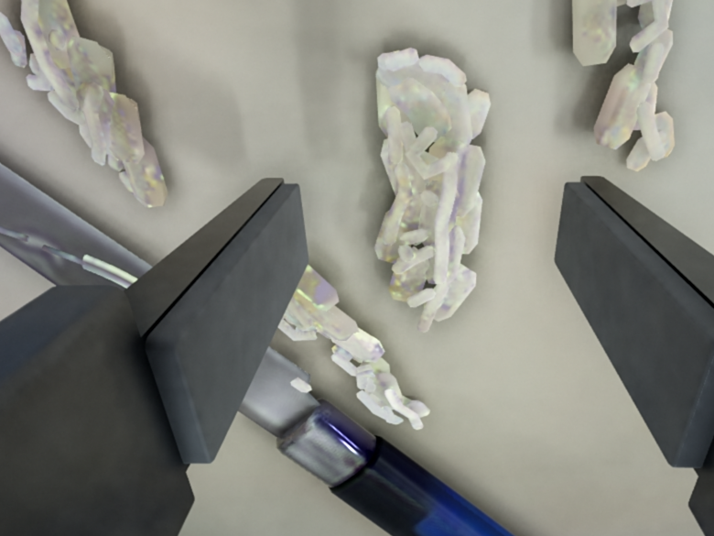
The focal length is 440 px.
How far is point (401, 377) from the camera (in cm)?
13.9
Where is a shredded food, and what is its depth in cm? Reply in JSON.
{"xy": [312, 301], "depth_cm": 12.0}
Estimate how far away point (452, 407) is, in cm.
14.4
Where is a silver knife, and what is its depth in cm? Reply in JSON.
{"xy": [428, 515], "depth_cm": 14.5}
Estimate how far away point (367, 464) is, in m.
0.138
